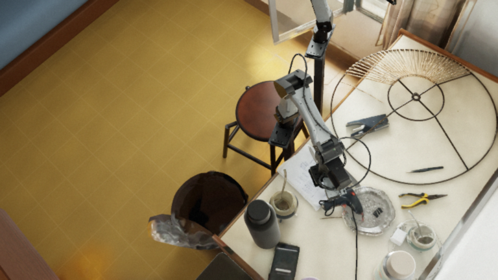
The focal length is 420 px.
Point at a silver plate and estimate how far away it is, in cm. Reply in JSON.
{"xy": [368, 221], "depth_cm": 148.5}
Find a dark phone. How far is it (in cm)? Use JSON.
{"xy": [281, 268], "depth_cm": 144.0}
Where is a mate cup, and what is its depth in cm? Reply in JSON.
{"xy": [284, 212], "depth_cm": 143.0}
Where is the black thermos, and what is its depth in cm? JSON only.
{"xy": [271, 233], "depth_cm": 132.9}
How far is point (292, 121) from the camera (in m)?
1.68
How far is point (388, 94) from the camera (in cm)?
159.2
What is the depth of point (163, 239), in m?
1.93
